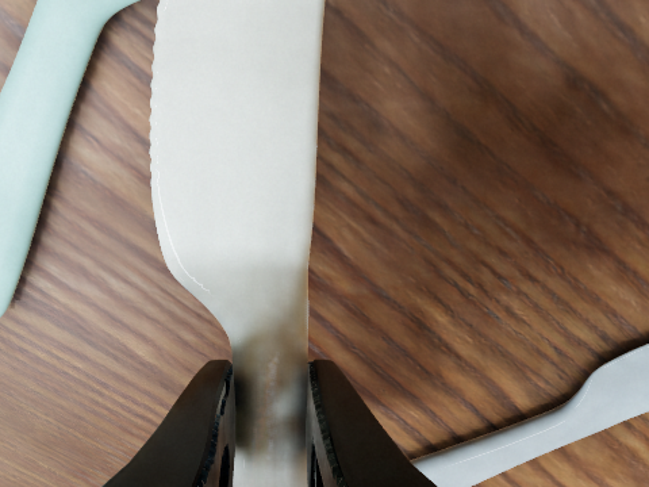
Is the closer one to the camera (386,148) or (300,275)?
(300,275)

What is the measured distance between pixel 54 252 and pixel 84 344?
31 mm

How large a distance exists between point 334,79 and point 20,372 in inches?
4.87

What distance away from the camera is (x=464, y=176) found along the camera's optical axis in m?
0.127

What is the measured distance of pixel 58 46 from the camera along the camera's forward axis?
104 mm

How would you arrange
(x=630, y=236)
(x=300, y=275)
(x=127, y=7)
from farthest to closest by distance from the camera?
(x=630, y=236) > (x=127, y=7) > (x=300, y=275)

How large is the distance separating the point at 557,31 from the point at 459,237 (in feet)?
0.155

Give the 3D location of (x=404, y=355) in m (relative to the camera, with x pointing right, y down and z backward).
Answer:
(0.021, 0.030, -0.156)

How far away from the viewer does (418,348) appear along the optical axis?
0.506ft

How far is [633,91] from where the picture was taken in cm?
11.7

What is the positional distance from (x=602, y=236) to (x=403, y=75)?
0.199ft

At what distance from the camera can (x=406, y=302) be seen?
146mm

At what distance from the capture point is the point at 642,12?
0.359 ft

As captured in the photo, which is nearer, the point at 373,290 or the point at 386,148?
the point at 386,148

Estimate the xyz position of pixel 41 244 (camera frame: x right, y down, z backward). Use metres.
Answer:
(-0.070, 0.000, -0.137)

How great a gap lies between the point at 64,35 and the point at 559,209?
10.9cm

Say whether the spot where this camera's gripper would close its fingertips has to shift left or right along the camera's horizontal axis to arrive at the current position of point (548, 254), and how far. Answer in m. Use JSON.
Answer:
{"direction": "right", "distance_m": 0.062}

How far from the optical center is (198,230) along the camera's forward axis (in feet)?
0.256

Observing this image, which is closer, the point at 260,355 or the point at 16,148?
the point at 260,355

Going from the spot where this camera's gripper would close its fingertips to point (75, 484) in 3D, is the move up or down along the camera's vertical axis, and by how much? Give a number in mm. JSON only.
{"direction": "down", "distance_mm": 57}

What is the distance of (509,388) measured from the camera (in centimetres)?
16.2

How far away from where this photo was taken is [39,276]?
142 mm

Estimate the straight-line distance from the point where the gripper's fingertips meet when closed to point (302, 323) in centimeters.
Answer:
2.0

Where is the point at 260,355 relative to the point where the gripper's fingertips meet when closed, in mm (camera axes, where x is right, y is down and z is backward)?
(0, -8, 13)

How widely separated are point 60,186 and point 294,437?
0.261 feet

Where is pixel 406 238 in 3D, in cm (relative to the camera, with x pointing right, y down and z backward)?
(1.9, -0.1, -13.6)

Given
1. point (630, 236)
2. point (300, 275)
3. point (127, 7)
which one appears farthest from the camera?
point (630, 236)
